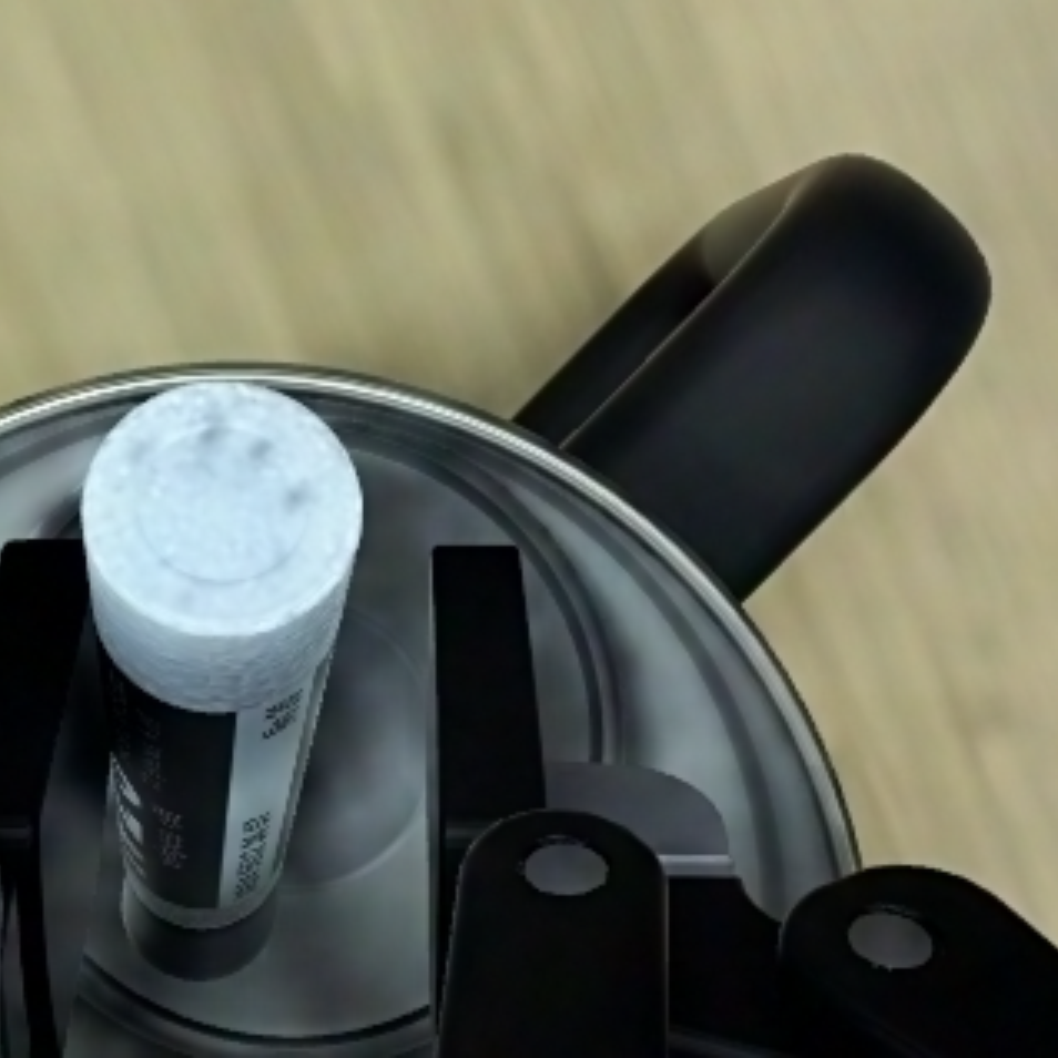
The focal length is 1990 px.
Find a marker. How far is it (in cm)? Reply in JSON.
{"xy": [184, 657], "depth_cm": 13.0}
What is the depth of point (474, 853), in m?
0.118
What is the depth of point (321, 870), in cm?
23.8
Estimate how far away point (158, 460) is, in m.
0.130
